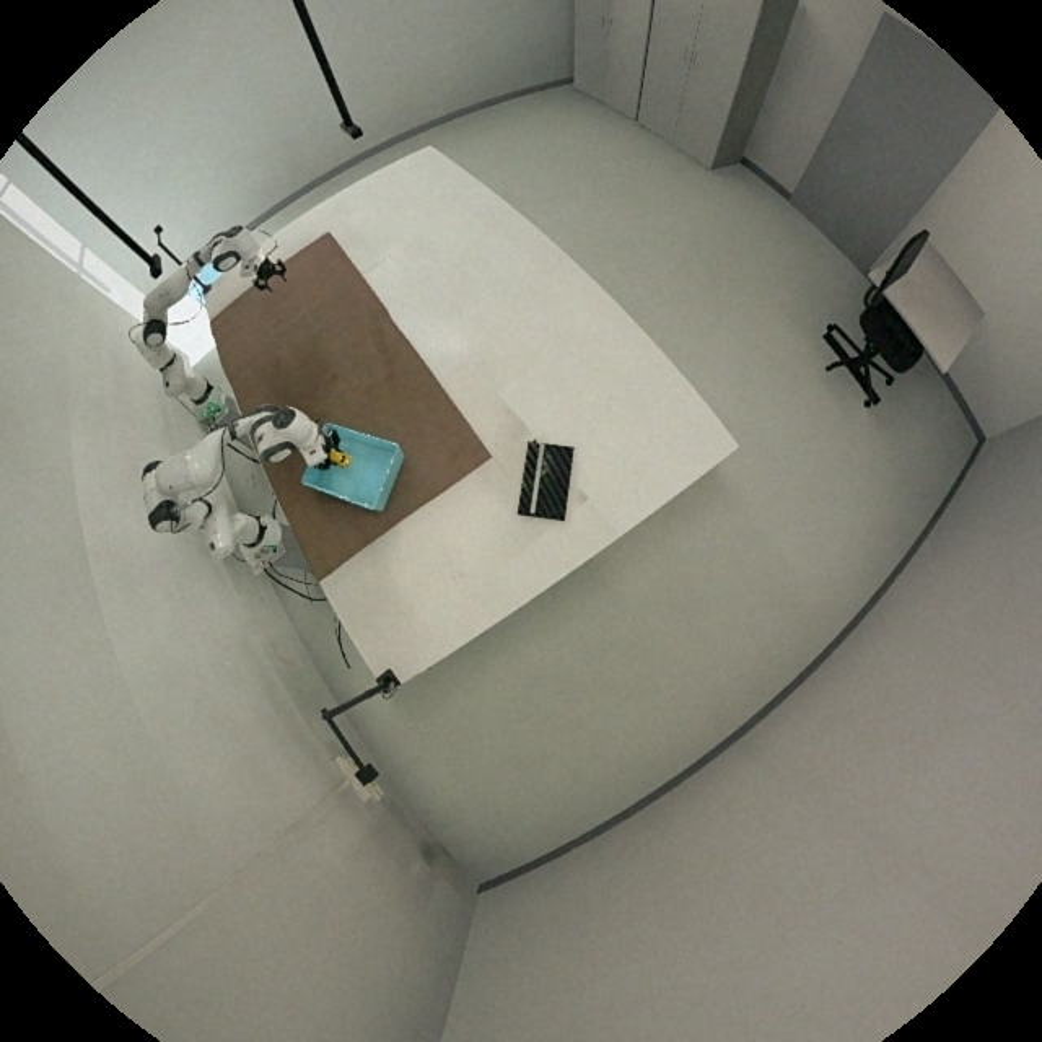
Prompt: Before I pick it up, is the black ribbed slab wider than 10 cm?
Response: Yep

Prompt: Can u tell how long the black ribbed slab is
Response: 26 cm

